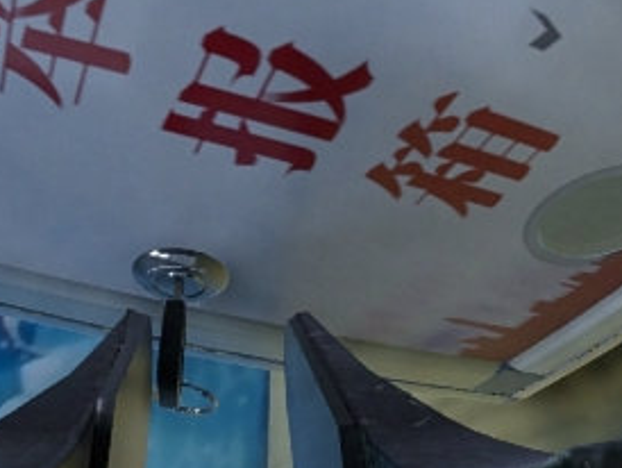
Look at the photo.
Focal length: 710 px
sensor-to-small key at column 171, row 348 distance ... 14.2 cm
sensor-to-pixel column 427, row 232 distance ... 15.1 cm
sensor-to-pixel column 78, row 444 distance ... 7.9 cm
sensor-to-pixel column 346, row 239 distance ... 15.3 cm
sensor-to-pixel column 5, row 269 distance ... 16.2 cm
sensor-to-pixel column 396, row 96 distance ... 11.6 cm
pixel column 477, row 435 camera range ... 8.2 cm
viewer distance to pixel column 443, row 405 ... 29.5 cm
